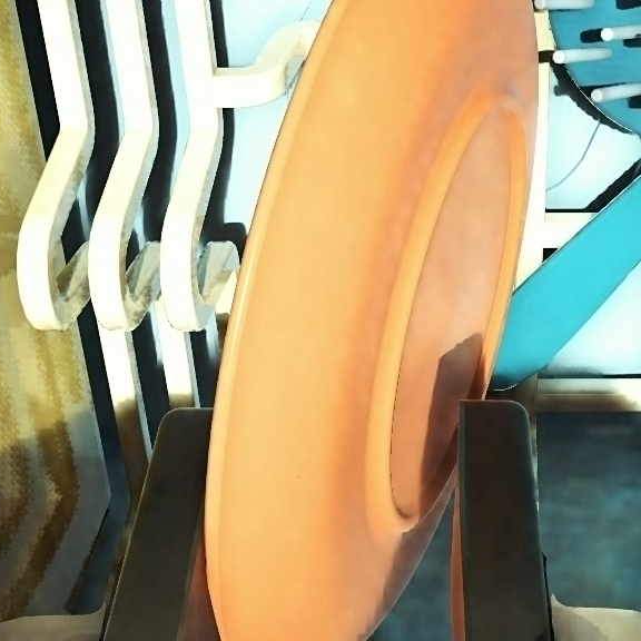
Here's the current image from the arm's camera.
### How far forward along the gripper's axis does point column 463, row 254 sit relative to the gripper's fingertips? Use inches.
That'd be 1.0 inches.

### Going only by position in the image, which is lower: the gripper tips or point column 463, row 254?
The gripper tips are lower in the image.

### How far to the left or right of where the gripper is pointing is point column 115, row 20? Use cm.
My estimate is 3.1 centimetres to the left.

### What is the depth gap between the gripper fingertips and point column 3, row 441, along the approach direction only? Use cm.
Looks like 2.9 centimetres.

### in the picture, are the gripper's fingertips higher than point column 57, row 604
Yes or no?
Yes.

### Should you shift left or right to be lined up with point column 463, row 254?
I'm going with right.

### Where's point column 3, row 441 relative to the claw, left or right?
left

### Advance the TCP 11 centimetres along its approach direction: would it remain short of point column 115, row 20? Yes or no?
No.

